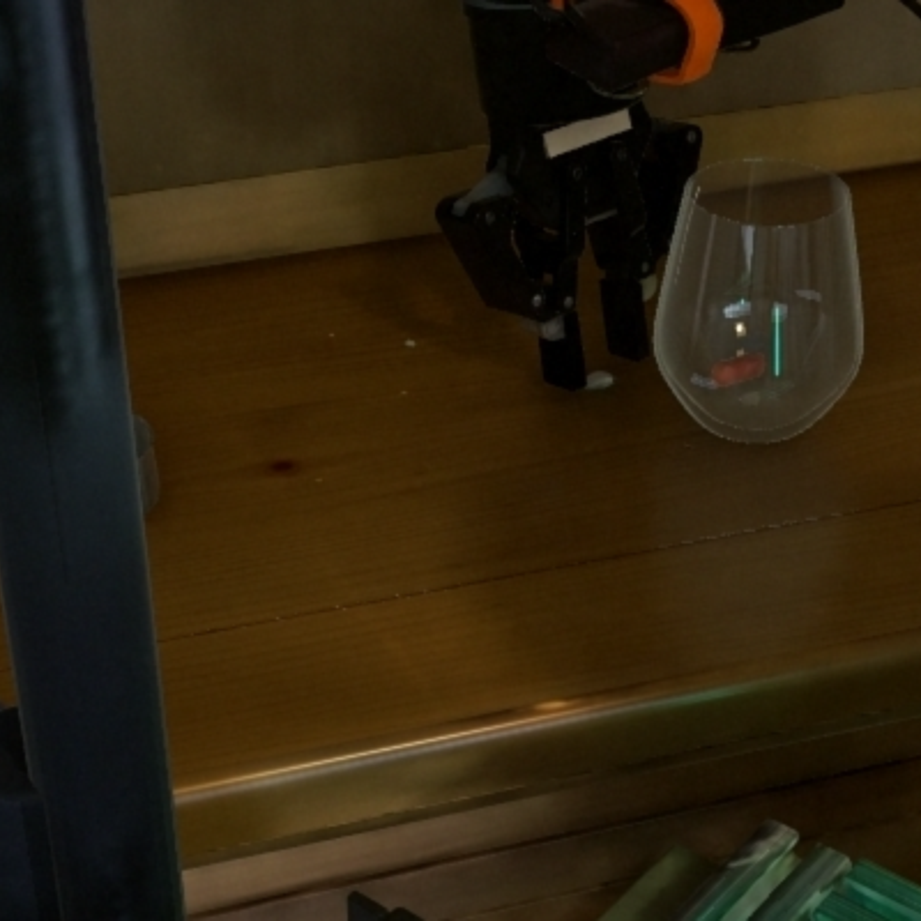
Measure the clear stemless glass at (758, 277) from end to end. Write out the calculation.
True size ≈ 12.3 cm
Edges: (758, 156), (758, 441)
Size in pixels = 441 − 156 = 285 px
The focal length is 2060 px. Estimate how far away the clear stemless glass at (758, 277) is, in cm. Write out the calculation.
Depth = focal length × true size ÷ size in pixels = 2060 × 12.3 ÷ 285 = 88.9 cm
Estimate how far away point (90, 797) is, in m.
0.46
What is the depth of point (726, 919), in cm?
75.4
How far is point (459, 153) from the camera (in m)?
1.05
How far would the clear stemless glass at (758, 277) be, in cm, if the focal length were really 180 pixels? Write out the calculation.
Depth = focal length × true size ÷ size in pixels = 180 × 12.3 ÷ 285 = 7.8 cm
